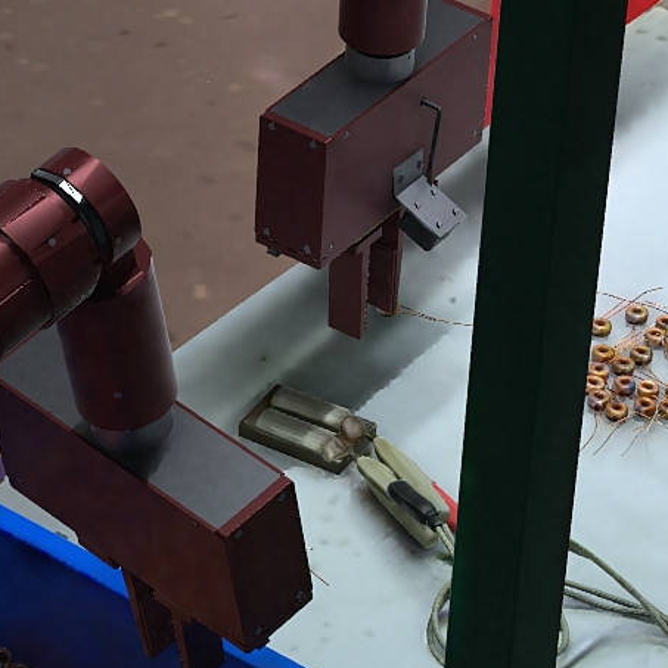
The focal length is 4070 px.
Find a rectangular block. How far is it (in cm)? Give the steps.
Location: (317, 432)
Edge pixels: (253, 407), (362, 450)
Size in pixels = √((362 − 253)² + (450 − 407)²) = 117 px
True size ≈ 6.7 cm
Distance = focal length × true size ÷ size in pixels = 4070 × 6.7 ÷ 117 = 233.1 cm
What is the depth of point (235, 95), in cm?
384.8
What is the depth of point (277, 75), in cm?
387.9
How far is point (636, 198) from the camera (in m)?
2.479
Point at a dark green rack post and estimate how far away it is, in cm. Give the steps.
Location: (525, 571)
Edge pixels: (464, 418), (580, 429)
Size in pixels = √((580 − 464)² + (429 − 418)²) = 117 px
True size ≈ 5.2 cm
Distance = focal length × true size ÷ size in pixels = 4070 × 5.2 ÷ 117 = 180.9 cm
